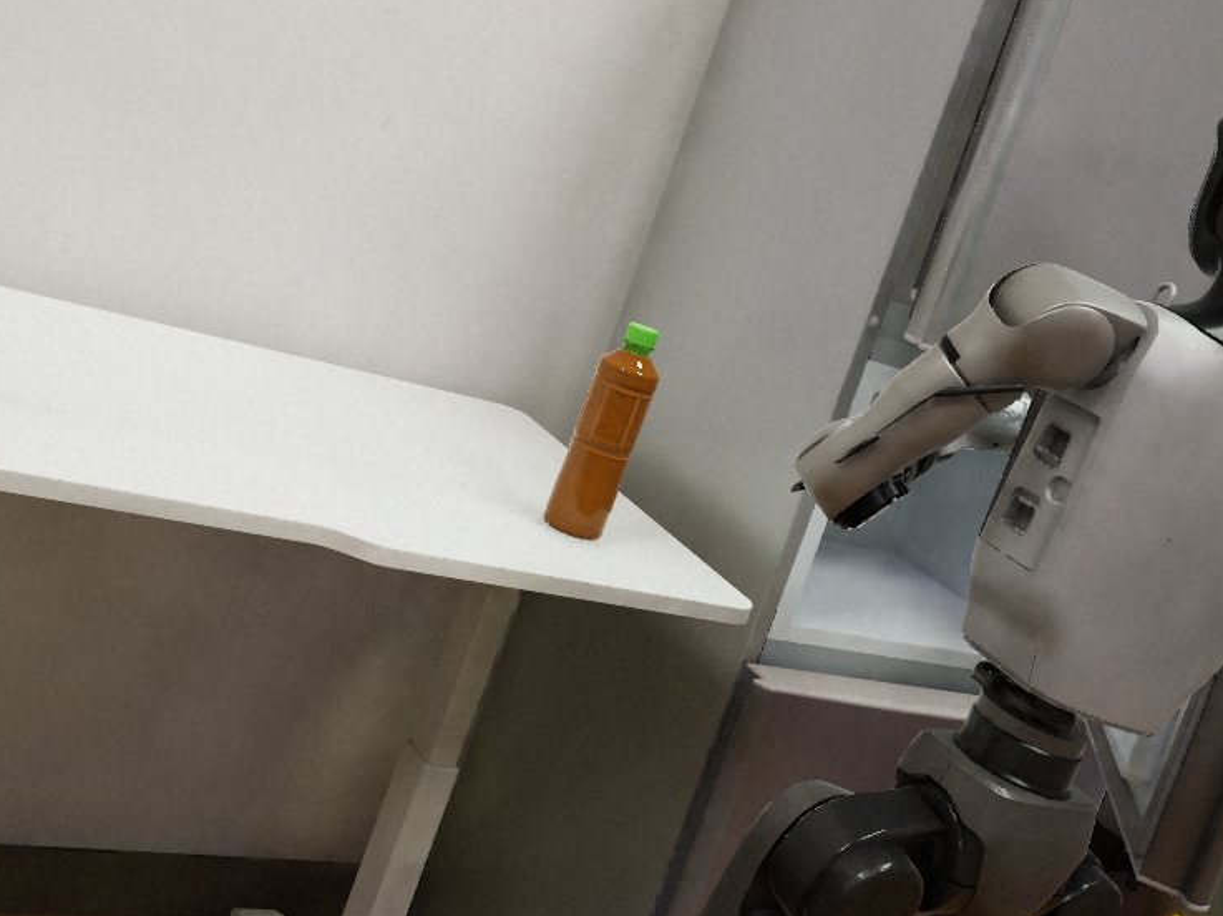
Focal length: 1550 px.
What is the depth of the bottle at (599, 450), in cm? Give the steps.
Actual size ≈ 19.4 cm
Edge pixels: (568, 535), (638, 345)
Apparent size = √((638 - 568)² + (535 - 345)²) = 202 px
Distance from the camera = focal length × actual size / apparent size = 1550 × 19.4 / 202 = 148.9 cm
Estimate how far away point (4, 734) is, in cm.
179.1
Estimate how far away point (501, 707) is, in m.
2.003
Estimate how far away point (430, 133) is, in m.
1.848
